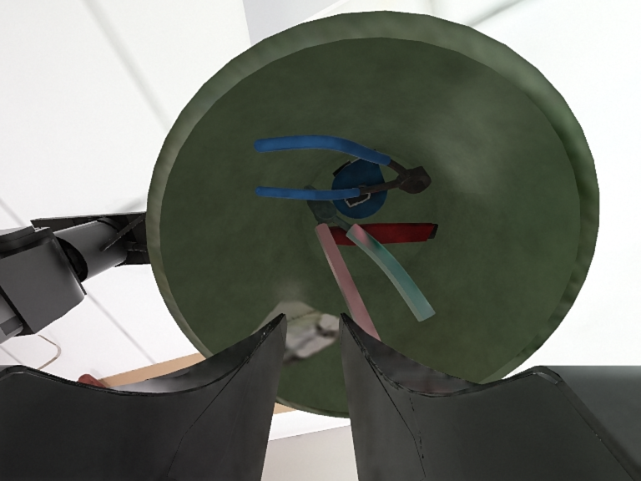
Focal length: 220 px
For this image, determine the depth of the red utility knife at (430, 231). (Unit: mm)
266 millimeters.

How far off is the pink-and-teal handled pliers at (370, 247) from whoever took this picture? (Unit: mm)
233 millimeters.

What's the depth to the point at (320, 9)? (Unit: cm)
20.6 centimeters.

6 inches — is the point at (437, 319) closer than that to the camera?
No.

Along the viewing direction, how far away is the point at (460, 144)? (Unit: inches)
6.0 inches.

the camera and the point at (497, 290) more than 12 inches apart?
No.

